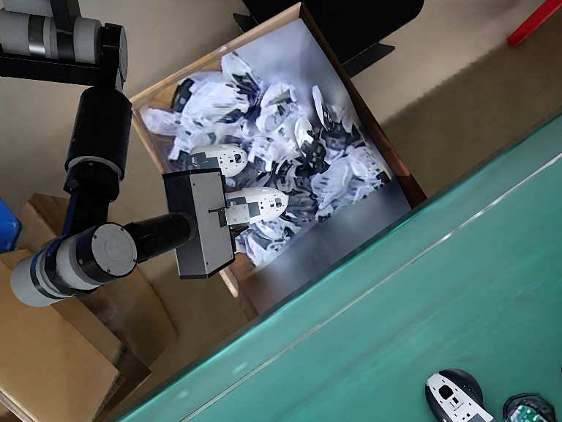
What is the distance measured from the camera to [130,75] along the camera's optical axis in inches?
50.75

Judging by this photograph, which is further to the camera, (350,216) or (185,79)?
(350,216)

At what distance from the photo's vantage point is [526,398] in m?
0.52

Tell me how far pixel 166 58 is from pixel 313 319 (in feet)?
3.79

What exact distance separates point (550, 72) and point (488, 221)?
119.2 centimetres

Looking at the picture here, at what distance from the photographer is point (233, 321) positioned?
1.24 meters

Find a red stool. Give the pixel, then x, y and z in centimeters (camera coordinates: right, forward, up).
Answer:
[538, 18], at (86.5, 119.5, 64.6)

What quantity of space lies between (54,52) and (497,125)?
1391 millimetres

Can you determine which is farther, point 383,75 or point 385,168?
point 383,75

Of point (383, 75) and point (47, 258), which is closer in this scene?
point (47, 258)

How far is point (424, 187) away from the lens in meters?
1.29

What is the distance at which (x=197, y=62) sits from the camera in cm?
67.8

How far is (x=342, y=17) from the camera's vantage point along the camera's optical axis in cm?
100.1

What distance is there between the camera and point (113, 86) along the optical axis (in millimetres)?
458

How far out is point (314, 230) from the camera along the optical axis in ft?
2.44

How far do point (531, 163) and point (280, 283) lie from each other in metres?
0.47

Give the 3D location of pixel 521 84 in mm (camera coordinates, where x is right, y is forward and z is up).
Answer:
(898, 1329, 472)

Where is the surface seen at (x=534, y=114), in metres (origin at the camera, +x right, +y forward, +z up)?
(0.943, 1.323, 0.358)
